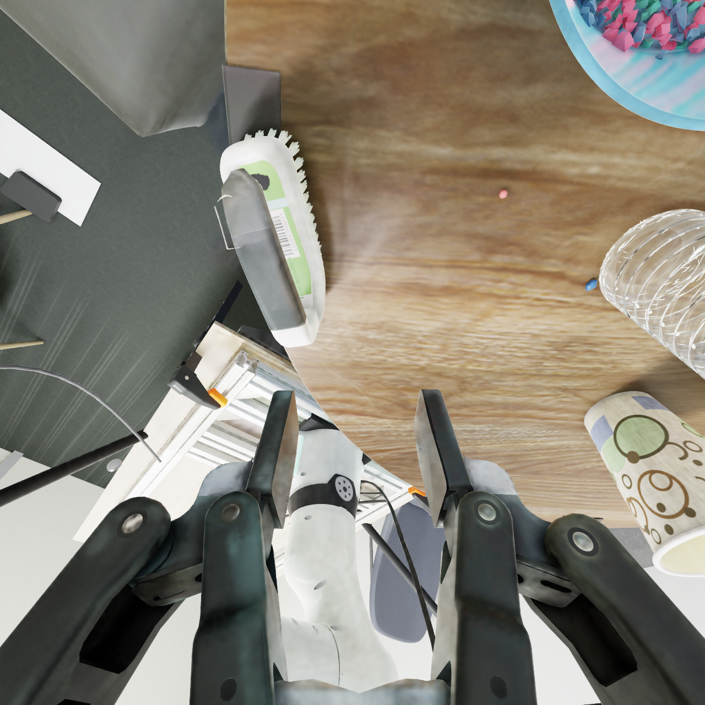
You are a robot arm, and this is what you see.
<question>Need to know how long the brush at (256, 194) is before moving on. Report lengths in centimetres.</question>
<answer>Around 10.0 centimetres</answer>
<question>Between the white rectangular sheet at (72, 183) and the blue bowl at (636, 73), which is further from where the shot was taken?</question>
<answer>The white rectangular sheet</answer>
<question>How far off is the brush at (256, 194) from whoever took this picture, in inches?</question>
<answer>Around 5.3 inches</answer>
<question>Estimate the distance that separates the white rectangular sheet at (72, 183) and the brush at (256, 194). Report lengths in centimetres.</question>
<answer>Around 143.9 centimetres</answer>
